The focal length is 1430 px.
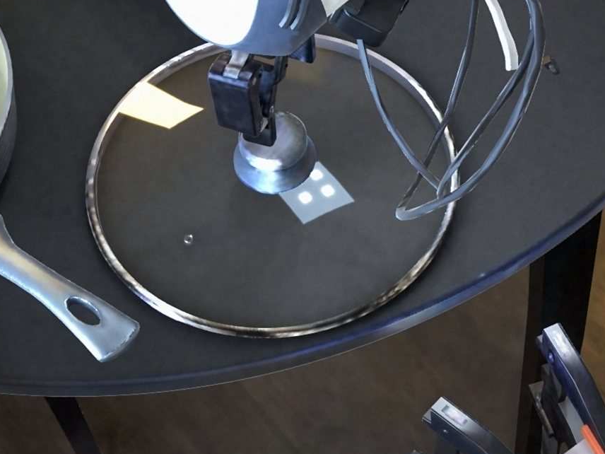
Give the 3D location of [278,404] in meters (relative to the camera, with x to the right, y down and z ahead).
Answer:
(-0.031, 0.224, 1.798)

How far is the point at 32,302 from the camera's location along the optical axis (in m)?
1.008

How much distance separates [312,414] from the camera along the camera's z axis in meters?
1.789

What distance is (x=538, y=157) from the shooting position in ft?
3.470

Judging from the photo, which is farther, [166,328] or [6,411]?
[6,411]

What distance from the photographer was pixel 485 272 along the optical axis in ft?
3.298

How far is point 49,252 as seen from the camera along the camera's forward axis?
1031 millimetres

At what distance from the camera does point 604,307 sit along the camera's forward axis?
6.082 ft

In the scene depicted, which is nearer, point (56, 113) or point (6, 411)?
point (56, 113)

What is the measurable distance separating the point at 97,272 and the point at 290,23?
42.9 cm

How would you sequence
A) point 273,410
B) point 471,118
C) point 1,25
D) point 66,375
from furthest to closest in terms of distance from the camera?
point 273,410 > point 1,25 > point 471,118 > point 66,375

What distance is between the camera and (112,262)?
3.321ft

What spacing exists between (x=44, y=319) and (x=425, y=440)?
85.5 cm

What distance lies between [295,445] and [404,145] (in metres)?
1.034

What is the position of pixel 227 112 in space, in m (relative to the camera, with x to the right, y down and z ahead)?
(-0.046, -0.071, 0.878)

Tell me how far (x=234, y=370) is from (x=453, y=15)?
35.3 centimetres

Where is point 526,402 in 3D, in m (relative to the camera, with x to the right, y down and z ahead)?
(0.244, 0.192, 1.556)

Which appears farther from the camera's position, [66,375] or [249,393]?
[249,393]

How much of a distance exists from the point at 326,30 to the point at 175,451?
0.789 m

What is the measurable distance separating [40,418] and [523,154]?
940mm

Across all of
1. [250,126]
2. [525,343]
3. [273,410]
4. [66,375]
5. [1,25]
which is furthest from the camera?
[273,410]

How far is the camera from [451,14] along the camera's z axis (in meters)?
1.138

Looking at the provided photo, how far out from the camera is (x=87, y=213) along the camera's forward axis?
104.8 centimetres
